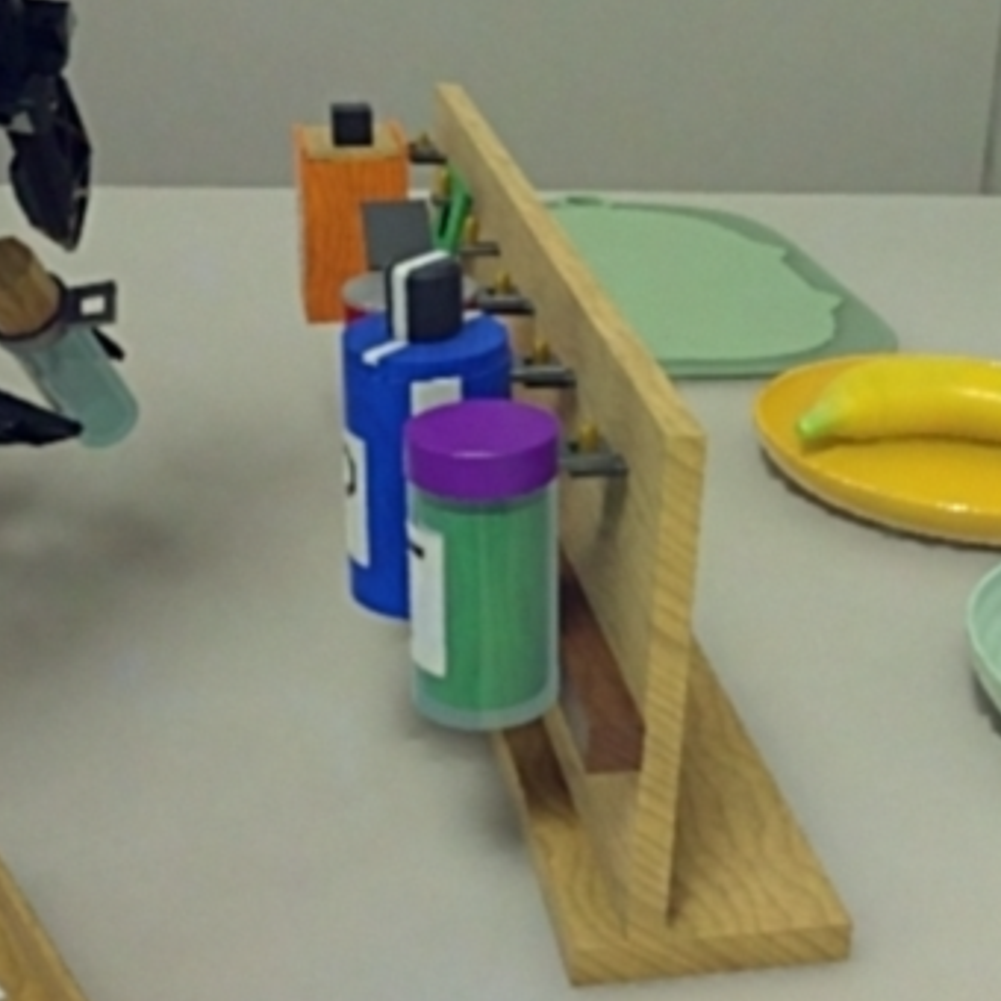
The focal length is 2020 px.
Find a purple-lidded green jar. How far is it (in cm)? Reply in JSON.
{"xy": [504, 575], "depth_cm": 50.4}
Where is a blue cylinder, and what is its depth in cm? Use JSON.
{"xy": [401, 334], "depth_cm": 56.1}
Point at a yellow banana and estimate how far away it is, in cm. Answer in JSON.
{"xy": [993, 395], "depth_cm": 91.3}
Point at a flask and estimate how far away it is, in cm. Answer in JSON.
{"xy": [63, 345], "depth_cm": 62.8}
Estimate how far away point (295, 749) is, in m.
0.623
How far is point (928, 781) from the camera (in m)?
0.639
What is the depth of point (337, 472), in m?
0.839
